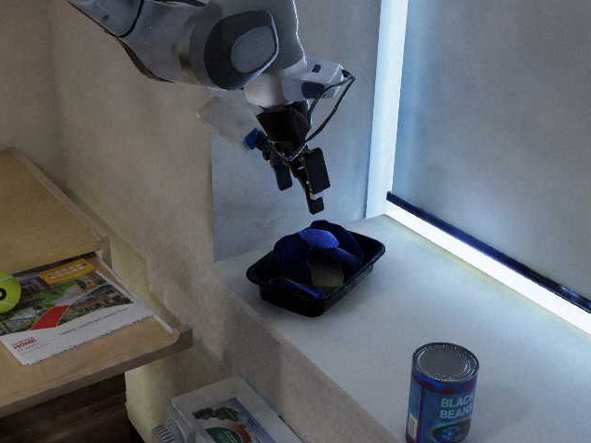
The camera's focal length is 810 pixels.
nearer to lens (the blue can at pixel (x=447, y=381) / the printed leaflet at pixel (x=235, y=431)): the blue can
nearer to lens (pixel (x=493, y=50) / pixel (x=288, y=31)): pixel (x=288, y=31)
nearer to lens (pixel (x=141, y=385) / the blue sock at pixel (x=288, y=252)): the blue sock at pixel (x=288, y=252)
nearer to lens (pixel (x=77, y=89) / pixel (x=321, y=235)): pixel (x=321, y=235)
the yellow green tennis ball at pixel (x=6, y=295) z-depth: 1.28 m
pixel (x=65, y=310) z distance from camera: 1.32 m
